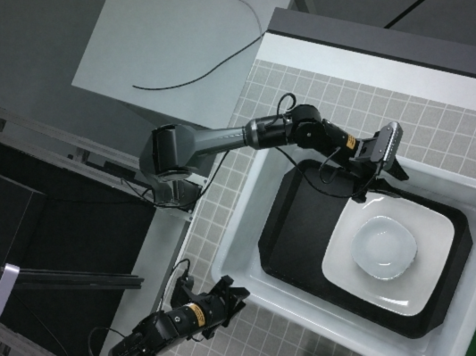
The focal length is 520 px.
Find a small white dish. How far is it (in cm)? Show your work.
Pixel: (374, 250)
Edges: (361, 226), (405, 269)
Apparent span = sqrt((405 - 361)**2 + (269 - 226)**2) = 62 px
Actual span ~ 12.6 cm
Depth = focal length * actual span / apparent span = 520 * 12.6 / 62 = 105.7 cm
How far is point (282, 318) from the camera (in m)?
1.216
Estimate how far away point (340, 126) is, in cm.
126.3
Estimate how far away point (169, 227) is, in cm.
139.6
